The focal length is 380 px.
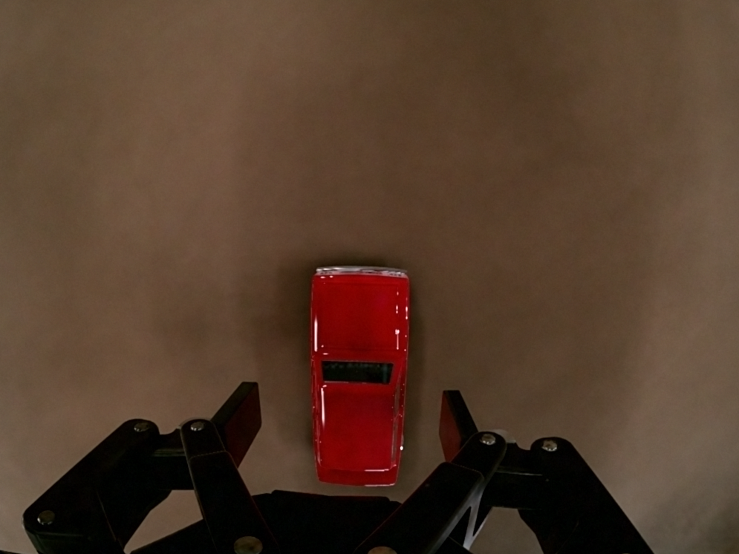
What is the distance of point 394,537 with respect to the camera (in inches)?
2.37

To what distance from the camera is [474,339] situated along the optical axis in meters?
0.189

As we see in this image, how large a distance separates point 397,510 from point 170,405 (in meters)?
0.186

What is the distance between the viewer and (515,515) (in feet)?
0.681

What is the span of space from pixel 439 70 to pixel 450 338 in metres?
0.136

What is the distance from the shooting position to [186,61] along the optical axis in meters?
0.169

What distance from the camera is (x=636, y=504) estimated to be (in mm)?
207

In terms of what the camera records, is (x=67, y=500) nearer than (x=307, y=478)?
Yes

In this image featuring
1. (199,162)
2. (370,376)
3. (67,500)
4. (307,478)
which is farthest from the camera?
(307,478)

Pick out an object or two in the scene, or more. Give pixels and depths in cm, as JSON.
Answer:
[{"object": "red toy car", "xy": [355, 308], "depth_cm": 16.1}]

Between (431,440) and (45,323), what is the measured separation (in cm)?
26.8

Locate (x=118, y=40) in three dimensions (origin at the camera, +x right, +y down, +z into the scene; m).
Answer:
(-0.155, -0.146, 0.166)

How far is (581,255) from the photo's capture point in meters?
0.180

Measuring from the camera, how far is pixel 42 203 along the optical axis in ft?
0.602

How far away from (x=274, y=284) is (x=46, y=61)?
0.239 metres

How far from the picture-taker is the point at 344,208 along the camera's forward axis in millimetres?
180

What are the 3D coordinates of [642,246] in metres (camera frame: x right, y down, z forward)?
(0.156, -0.018, 0.178)

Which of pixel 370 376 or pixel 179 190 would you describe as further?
pixel 179 190
